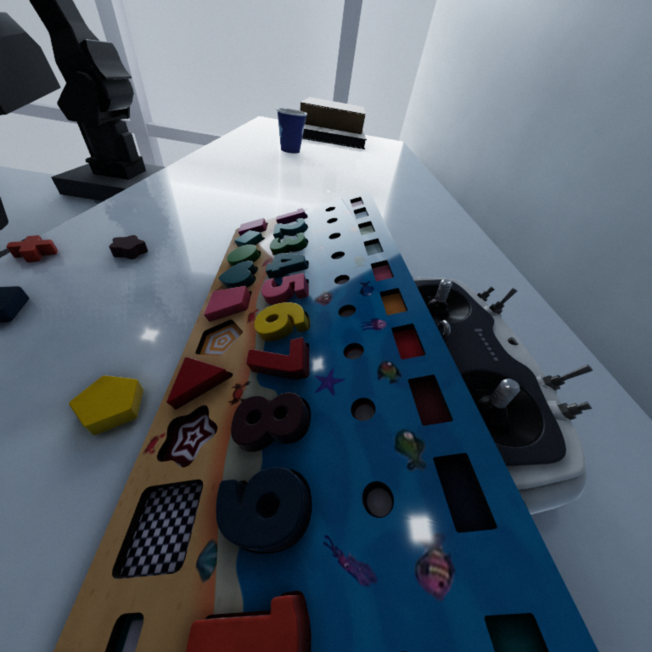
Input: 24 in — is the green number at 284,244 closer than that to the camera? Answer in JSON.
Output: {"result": true}
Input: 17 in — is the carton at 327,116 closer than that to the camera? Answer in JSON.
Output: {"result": false}
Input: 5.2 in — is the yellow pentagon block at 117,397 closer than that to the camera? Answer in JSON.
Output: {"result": false}
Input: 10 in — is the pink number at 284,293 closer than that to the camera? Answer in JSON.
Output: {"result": true}
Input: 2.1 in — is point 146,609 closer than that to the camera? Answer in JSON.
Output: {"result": false}
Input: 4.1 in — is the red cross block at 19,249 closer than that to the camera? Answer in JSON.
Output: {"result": false}
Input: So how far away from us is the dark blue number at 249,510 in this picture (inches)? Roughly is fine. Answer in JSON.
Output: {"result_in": 4}
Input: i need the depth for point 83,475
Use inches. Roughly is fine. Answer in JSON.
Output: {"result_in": 6}
